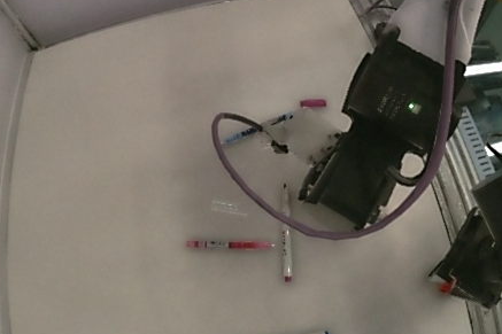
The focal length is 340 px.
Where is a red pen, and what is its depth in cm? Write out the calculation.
Location: (197, 243)
Opposite edges: (186, 245), (275, 245)
Apparent size = 275 - 186 = 89 px
True size ≈ 12.2 cm
Depth = focal length × true size / apparent size = 340 × 12.2 / 89 = 46.6 cm
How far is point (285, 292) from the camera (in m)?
0.421
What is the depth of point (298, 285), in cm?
42.4
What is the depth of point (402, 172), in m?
0.482
